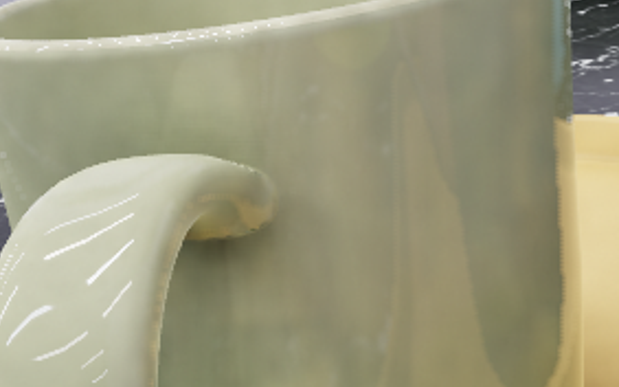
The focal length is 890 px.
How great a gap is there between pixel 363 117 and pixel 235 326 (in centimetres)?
2.9

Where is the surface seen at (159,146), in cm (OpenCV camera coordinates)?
(-1.6, -0.5, 9.6)

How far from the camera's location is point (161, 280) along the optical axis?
6.7 cm

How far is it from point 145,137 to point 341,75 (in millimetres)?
22

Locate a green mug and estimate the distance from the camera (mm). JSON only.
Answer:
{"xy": [235, 209], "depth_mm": 89}

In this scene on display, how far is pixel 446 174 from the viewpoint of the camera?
101 mm

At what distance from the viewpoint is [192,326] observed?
10.4 centimetres

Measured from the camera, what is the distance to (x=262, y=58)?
0.091 meters

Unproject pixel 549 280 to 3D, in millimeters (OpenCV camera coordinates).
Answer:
(32, 11, 118)

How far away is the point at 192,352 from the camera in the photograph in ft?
0.347

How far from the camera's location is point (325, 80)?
93 millimetres

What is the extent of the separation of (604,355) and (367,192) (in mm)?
107

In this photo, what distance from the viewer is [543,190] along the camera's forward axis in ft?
0.373

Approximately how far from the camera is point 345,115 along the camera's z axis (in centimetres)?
9.4
